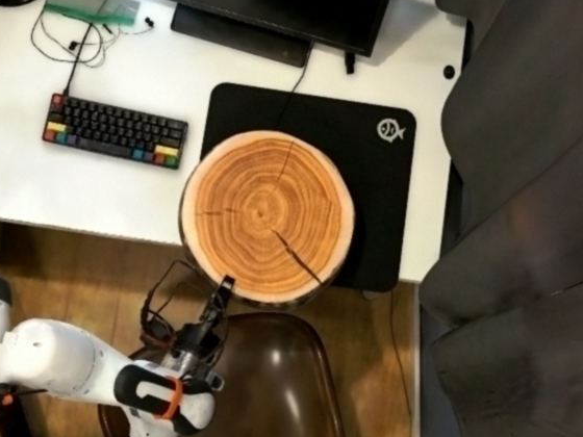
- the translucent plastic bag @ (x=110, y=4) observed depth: 2.23 m
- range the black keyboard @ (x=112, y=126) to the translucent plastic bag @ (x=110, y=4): 0.29 m
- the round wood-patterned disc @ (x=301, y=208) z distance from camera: 2.01 m
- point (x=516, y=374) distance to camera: 1.54 m
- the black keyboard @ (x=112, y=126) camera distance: 2.15 m
